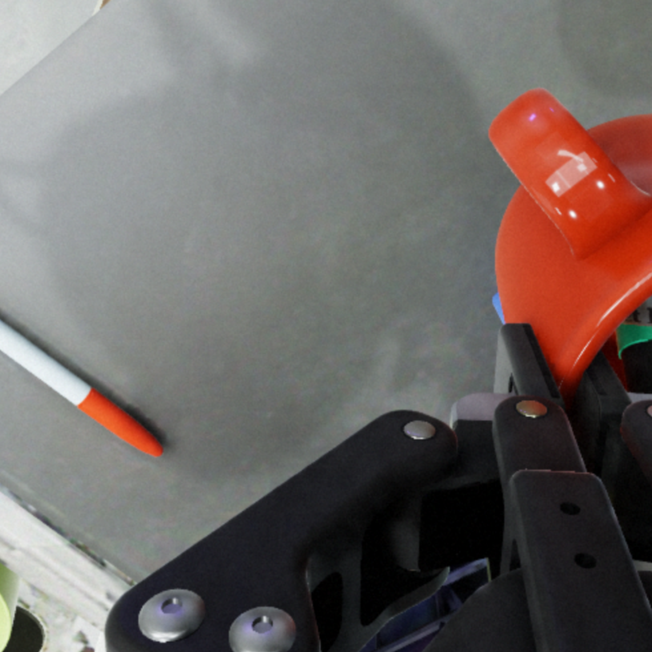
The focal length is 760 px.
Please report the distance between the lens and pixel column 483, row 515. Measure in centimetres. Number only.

12.2

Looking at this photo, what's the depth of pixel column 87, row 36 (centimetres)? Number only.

32.0

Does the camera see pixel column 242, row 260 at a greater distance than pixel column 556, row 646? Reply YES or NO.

YES.

